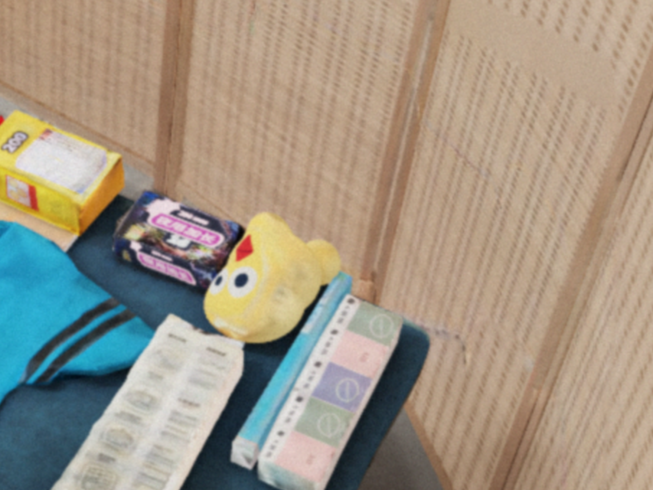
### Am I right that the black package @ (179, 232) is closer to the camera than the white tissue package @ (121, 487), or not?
Nope.

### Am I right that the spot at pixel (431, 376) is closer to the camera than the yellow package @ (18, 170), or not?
Nope.

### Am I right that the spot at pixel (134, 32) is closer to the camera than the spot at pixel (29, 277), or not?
Nope.

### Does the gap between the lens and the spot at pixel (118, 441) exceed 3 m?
Nope.

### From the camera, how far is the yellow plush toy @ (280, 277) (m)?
1.84

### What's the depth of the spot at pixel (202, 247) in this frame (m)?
1.92

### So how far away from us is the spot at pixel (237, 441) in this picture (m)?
1.74

